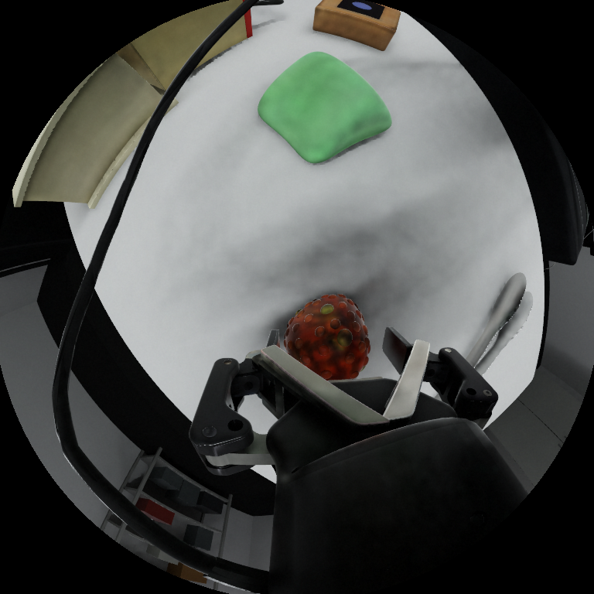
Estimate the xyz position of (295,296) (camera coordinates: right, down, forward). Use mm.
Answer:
(-2, 0, 177)

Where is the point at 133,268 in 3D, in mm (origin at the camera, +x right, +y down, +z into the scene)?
(-165, -28, 165)

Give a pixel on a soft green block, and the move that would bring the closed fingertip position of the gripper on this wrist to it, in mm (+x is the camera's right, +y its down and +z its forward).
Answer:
(306, 116), offset (-22, -157, -62)

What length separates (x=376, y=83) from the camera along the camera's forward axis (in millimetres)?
121

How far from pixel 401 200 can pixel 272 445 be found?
0.196 m

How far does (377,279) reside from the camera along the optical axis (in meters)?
0.175

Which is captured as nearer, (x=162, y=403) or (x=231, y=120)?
(x=231, y=120)

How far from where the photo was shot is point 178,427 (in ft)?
3.896

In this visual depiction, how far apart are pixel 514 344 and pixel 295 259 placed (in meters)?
0.385

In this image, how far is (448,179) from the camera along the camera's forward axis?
0.490ft

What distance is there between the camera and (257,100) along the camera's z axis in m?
0.128

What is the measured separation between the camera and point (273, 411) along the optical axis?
10.2cm

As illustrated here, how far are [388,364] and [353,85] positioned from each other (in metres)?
0.244

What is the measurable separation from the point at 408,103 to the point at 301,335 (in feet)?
0.827

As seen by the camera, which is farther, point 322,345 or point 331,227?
point 331,227

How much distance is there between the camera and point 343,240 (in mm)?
166

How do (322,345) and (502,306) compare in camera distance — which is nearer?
(322,345)

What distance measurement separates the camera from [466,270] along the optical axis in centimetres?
17.5
